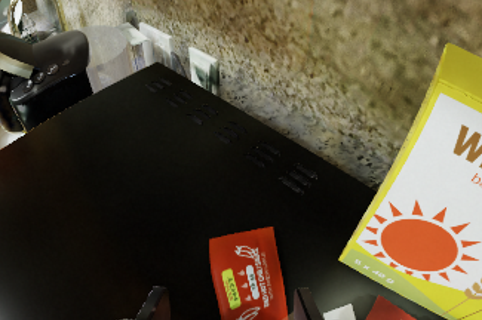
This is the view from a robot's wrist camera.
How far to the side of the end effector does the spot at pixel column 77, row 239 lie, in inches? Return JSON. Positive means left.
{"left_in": 4.9}

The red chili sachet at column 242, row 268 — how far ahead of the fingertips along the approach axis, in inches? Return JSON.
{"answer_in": 1.3}

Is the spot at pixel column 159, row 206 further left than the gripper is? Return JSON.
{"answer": true}

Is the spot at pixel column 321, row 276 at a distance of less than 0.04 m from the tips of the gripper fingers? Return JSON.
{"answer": false}

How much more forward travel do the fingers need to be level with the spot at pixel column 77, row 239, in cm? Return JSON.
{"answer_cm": 5.1}

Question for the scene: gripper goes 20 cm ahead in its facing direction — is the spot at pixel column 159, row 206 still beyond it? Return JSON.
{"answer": false}

